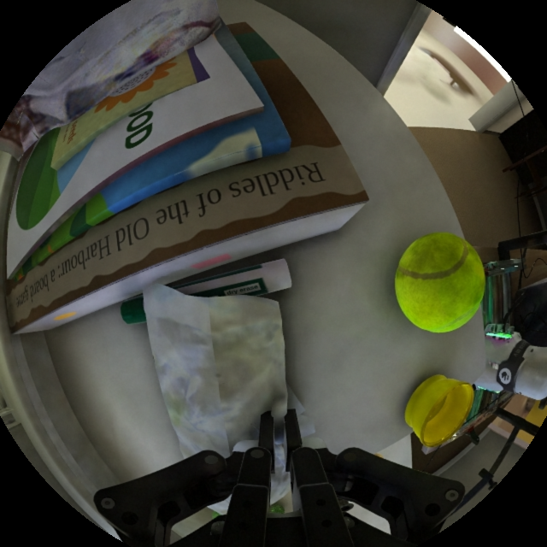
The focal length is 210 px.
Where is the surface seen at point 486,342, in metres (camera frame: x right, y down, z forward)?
(0.523, 0.169, 0.312)

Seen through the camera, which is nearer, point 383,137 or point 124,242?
point 124,242

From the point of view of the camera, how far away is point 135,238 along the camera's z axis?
0.085 m

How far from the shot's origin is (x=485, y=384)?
283mm

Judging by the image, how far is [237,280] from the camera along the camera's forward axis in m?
0.119

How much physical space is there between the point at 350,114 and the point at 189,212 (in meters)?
0.175

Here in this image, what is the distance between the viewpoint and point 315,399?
13.1cm

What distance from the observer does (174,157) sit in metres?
0.080

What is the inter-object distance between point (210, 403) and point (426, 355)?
0.540 ft

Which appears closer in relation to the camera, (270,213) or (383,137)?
(270,213)

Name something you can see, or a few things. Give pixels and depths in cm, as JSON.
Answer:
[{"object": "blue picture book", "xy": [193, 155], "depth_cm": 7.9}, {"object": "board game box", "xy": [203, 241], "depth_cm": 8.6}, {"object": "tennis ball", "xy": [426, 285], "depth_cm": 9.0}, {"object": "yellow cup", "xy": [430, 421], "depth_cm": 12.0}]

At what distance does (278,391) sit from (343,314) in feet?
0.215

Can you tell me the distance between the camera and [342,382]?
5.21 inches

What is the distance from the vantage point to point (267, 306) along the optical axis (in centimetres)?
11.6

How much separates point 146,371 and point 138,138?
0.510ft

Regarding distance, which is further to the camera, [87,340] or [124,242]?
[87,340]

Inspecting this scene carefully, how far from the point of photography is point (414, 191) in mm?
144

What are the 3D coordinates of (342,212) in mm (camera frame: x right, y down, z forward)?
(34, -30, 97)
